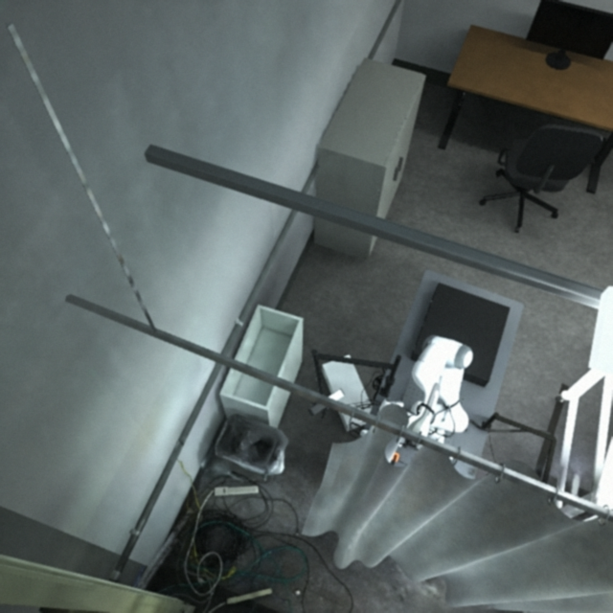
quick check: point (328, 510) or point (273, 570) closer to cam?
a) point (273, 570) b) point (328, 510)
b
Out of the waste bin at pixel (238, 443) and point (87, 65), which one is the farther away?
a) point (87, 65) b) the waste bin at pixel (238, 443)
b
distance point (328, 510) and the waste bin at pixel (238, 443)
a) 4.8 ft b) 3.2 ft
b
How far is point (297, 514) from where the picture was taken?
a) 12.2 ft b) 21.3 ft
a
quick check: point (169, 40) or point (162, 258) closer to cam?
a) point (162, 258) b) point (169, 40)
b
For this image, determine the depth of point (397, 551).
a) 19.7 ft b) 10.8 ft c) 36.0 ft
b
